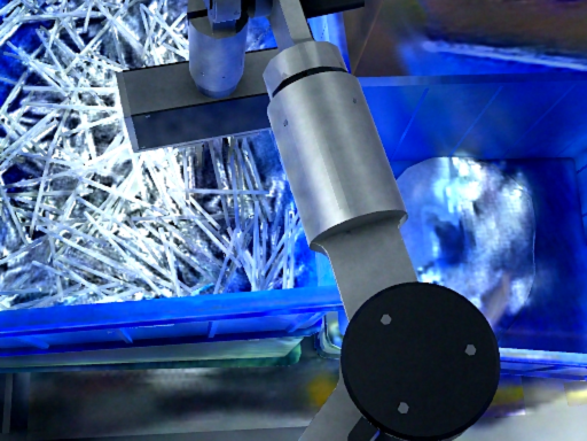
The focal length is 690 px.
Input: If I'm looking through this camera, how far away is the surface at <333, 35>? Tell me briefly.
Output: 25.3 inches from the camera.
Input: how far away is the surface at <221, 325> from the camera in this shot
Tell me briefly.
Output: Roughly 28.3 inches.
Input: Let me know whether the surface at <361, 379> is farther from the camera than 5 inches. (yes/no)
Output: Yes.
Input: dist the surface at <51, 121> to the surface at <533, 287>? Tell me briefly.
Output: roughly 36.2 inches
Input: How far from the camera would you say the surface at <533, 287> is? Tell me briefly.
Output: 51.2 inches.
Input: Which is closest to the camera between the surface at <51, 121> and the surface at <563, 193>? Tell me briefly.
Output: The surface at <51, 121> is nearer the lens.
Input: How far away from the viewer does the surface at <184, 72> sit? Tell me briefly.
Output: 22.7 inches, roughly.
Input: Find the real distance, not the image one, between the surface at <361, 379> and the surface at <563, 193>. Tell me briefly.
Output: About 47.6 inches apart.
